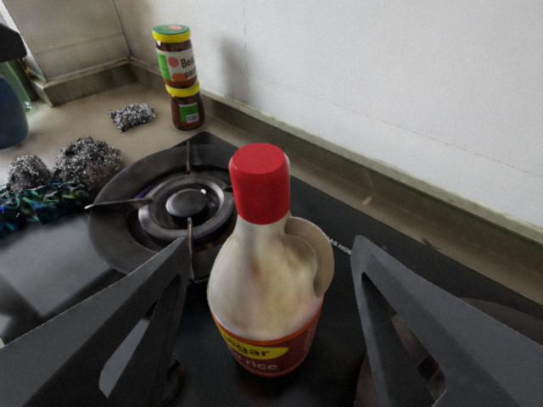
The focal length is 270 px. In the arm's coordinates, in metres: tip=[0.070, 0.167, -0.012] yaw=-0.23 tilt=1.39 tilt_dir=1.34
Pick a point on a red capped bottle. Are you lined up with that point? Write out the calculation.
Red capped bottle: at (249, 281)
Going straight down, the gripper lands at: (269, 320)
Offset right in the image ≈ -0.013 m
Offset up in the image ≈ 0.015 m
Image right, in the arm's axes = (cos(yaw), sin(yaw)) = (cos(-0.23), sin(-0.23)) = (0.974, -0.228)
Image up, in the arm's axes = (-sin(yaw), cos(yaw)) = (0.228, 0.974)
Move = offset right * image right + offset up * image up = -0.013 * (0.974, -0.228) + 0.015 * (0.228, 0.974) = (-0.009, 0.018) m
Goal = tip + move = (0.070, 0.167) + (-0.009, 0.018) = (0.061, 0.185) m
Distance to move = sqrt((-0.009)^2 + 0.018^2) = 0.02012 m
Lined up (within 0.02 m)? 0.02012 >= 0.02, so no
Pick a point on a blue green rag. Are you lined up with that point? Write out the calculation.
Blue green rag: at (53, 202)
Going straight down, the gripper lands at: (269, 320)
Offset right in the image ≈ -0.311 m
Offset up in the image ≈ 0.206 m
Image right, in the arm's axes = (cos(yaw), sin(yaw)) = (cos(-0.23), sin(-0.23)) = (0.974, -0.228)
Image up, in the arm's axes = (-sin(yaw), cos(yaw)) = (0.228, 0.974)
Move = offset right * image right + offset up * image up = -0.311 * (0.974, -0.228) + 0.206 * (0.228, 0.974) = (-0.256, 0.272) m
Goal = tip + move = (0.070, 0.167) + (-0.256, 0.272) = (-0.186, 0.439) m
Distance to move = sqrt((-0.256)^2 + 0.272^2) = 0.374 m
Lined up (within 0.02 m)? 0.374 >= 0.02, so no
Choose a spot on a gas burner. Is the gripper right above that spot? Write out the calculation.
Gas burner: at (108, 203)
Going straight down, the gripper lands at: (269, 320)
Offset right in the image ≈ -0.207 m
Offset up in the image ≈ 0.174 m
Image right, in the arm's axes = (cos(yaw), sin(yaw)) = (cos(-0.23), sin(-0.23)) = (0.974, -0.228)
Image up, in the arm's axes = (-sin(yaw), cos(yaw)) = (0.228, 0.974)
Move = offset right * image right + offset up * image up = -0.207 * (0.974, -0.228) + 0.174 * (0.228, 0.974) = (-0.162, 0.217) m
Goal = tip + move = (0.070, 0.167) + (-0.162, 0.217) = (-0.092, 0.384) m
Distance to move = sqrt((-0.162)^2 + 0.217^2) = 0.271 m
Lined up (within 0.02 m)? 0.271 >= 0.02, so no
